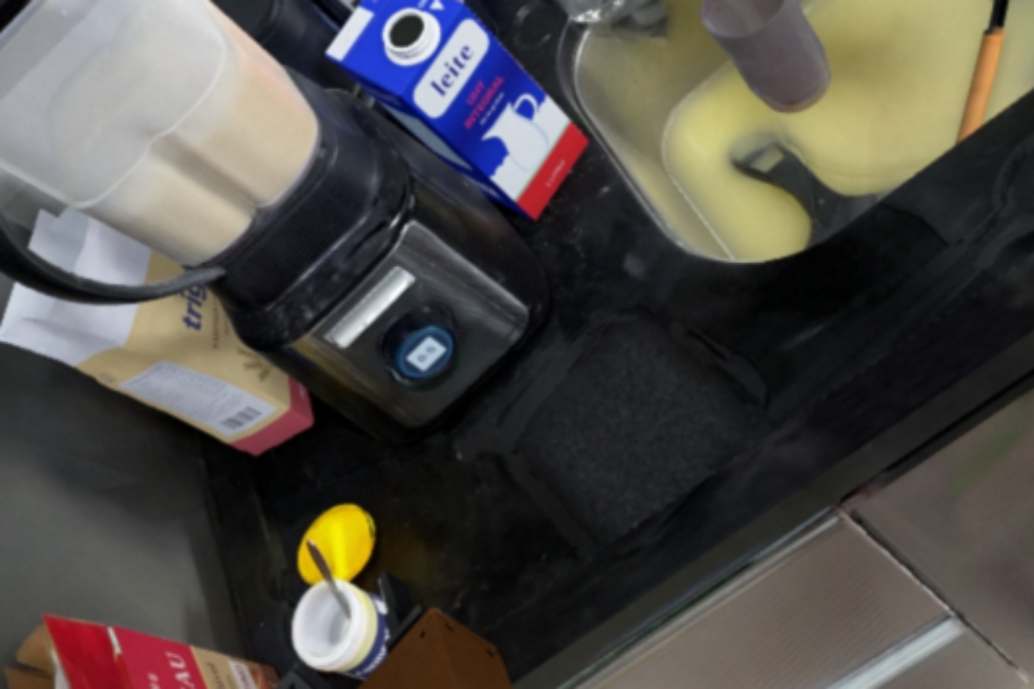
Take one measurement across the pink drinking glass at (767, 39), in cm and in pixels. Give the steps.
Real size ≈ 6.4 cm
Opposite edges: (730, 59), (806, 19)
Apparent size = √((806 - 730)² + (59 - 19)²) = 86 px
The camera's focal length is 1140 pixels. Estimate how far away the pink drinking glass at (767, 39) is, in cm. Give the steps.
Depth = focal length × real size / apparent size = 1140 × 6.4 / 86 = 84.8 cm
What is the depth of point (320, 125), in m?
0.673
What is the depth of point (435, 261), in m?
0.707
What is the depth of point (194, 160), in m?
0.624
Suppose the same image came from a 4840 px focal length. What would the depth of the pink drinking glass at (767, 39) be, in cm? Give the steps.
Depth = focal length × real size / apparent size = 4840 × 6.4 / 86 = 360.2 cm
